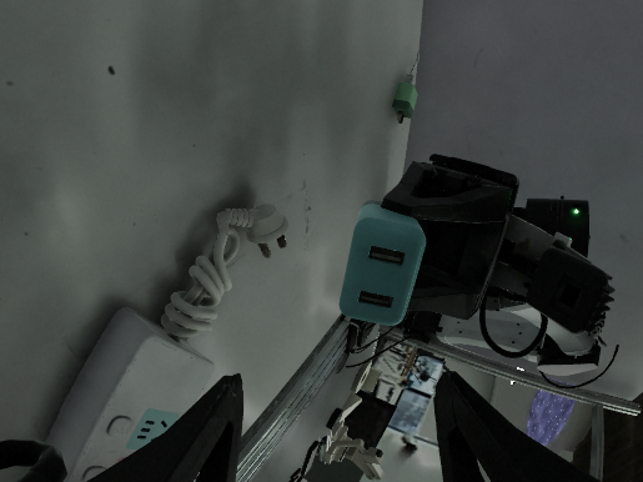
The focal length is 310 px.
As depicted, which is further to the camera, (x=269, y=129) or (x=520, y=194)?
(x=520, y=194)

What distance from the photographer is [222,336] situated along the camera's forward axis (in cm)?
24.3

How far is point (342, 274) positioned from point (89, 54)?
420 mm

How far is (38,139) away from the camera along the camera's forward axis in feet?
0.271

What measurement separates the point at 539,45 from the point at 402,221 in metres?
0.565

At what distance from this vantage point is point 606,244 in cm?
45.8

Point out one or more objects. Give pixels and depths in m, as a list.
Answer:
- green plug (402, 95): 0.411 m
- blue plug (387, 281): 0.109 m

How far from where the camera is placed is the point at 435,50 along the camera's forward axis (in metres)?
0.486

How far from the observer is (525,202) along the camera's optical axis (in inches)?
21.11

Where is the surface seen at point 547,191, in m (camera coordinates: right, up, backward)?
(0.458, 0.099, -0.497)

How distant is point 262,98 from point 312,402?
1.686ft

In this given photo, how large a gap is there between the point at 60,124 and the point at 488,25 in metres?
0.627

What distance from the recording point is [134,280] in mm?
152

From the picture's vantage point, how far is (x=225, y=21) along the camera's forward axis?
14.1 centimetres

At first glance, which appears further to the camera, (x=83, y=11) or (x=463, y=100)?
(x=463, y=100)

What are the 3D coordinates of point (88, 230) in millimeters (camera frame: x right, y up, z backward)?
(-113, 5, -118)

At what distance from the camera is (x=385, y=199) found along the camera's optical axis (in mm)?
127

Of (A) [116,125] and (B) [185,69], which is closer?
(A) [116,125]
